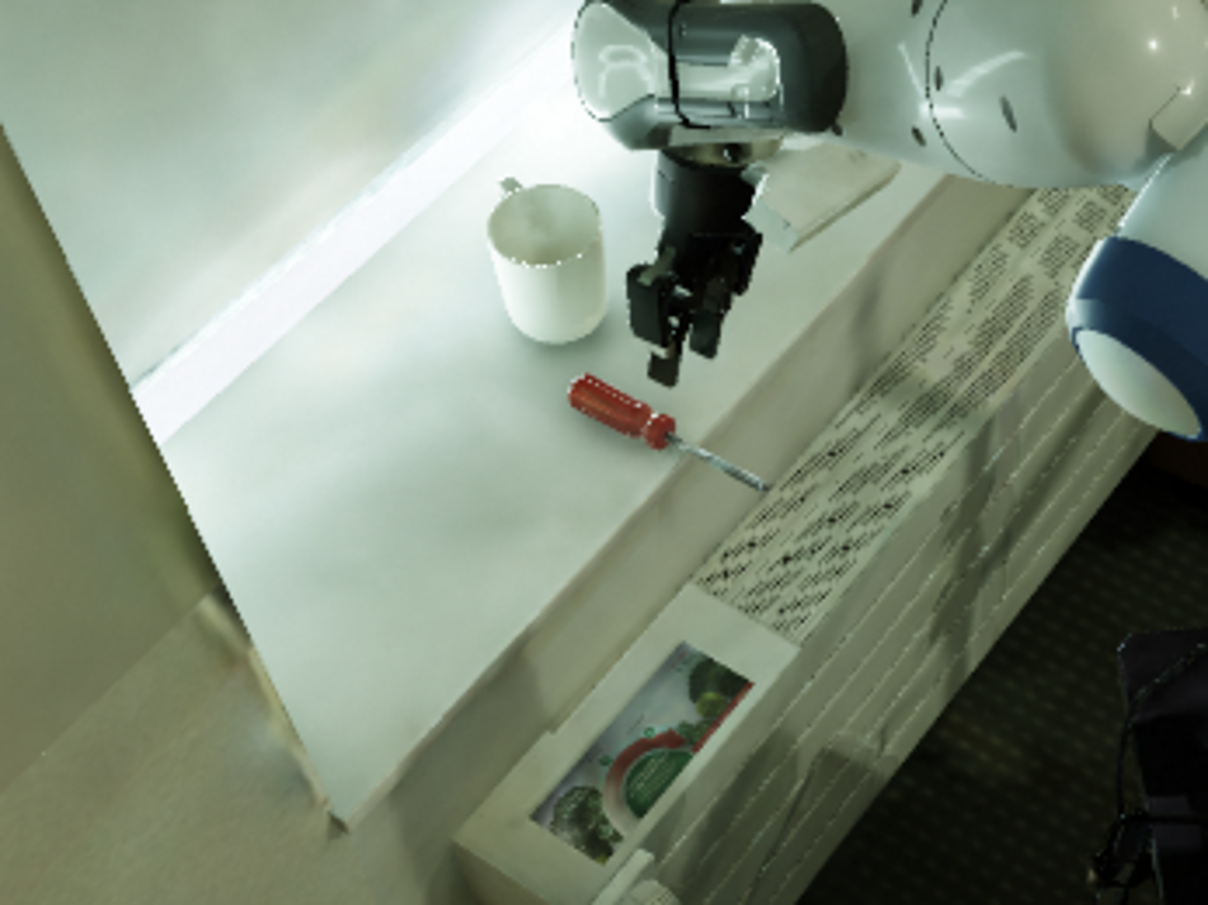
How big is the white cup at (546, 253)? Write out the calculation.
Real size ≈ 12.2 cm
Edges: (543, 184), (552, 341)
Size in the image = √((552 − 543)² + (341 − 184)²) = 157 px
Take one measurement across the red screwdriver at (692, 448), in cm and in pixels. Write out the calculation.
Real size ≈ 18.2 cm
Edges: (571, 385), (769, 489)
Size in the image = √((769 − 571)² + (489 − 385)²) = 224 px
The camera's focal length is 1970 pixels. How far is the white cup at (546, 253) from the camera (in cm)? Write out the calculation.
Depth = focal length × real size / size in the image = 1970 × 12.2 / 157 = 153.1 cm
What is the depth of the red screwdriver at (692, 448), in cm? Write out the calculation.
Depth = focal length × real size / size in the image = 1970 × 18.2 / 224 = 160.1 cm
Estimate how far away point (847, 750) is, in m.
1.90
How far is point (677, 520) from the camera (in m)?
1.62
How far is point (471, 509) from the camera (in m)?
1.51
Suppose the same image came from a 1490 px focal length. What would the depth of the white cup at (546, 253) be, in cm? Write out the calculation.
Depth = focal length × real size / size in the image = 1490 × 12.2 / 157 = 115.8 cm
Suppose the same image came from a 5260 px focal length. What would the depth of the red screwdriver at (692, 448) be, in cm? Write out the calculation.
Depth = focal length × real size / size in the image = 5260 × 18.2 / 224 = 427.4 cm
